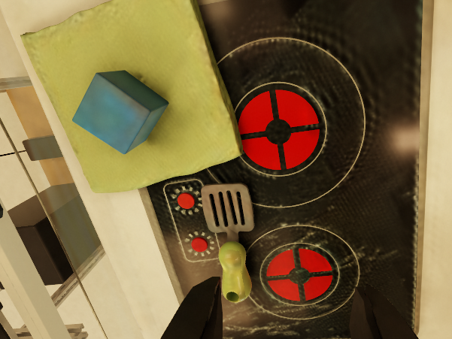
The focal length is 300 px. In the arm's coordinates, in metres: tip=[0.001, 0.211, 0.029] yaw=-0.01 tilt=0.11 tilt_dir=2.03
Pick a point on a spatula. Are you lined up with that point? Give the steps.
Spatula: at (238, 271)
Spot straight below the gripper: (286, 196)
Offset right in the picture ≈ -0.031 m
Offset up in the picture ≈ -0.050 m
Picture right, in the arm's axes = (cos(yaw), sin(yaw)) = (cos(-0.01), sin(-0.01)) = (1.000, -0.010)
Picture up, in the arm's axes = (-sin(yaw), cos(yaw)) = (0.010, 1.000)
Move = offset right · picture right + offset up · picture up = -0.031 · (1.000, -0.010) + (-0.050) · (0.010, 1.000) = (-0.032, -0.050) m
Goal = tip + move = (0.001, 0.211) + (-0.032, -0.050) = (-0.031, 0.161) m
Length of the move = √((-0.032)² + (-0.050)²) = 0.059 m
Lined up (within 0.02 m)? 0.059 ≥ 0.02, so no
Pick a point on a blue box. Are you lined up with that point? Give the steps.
Blue box: at (118, 123)
Spot straight below the gripper: (286, 196)
Offset right in the picture ≈ -0.087 m
Offset up in the picture ≈ 0.058 m
Picture right, in the arm's axes = (cos(yaw), sin(yaw)) = (cos(-0.01), sin(-0.01)) = (1.000, -0.010)
Picture up, in the arm's axes = (-sin(yaw), cos(yaw)) = (0.010, 1.000)
Move = offset right · picture right + offset up · picture up = -0.087 · (1.000, -0.010) + 0.058 · (0.010, 1.000) = (-0.086, 0.059) m
Goal = tip + move = (0.001, 0.211) + (-0.086, 0.059) = (-0.085, 0.270) m
Length of the move = √((-0.086)² + 0.059²) = 0.104 m
Lined up (within 0.02 m)? 0.104 ≥ 0.02, so no
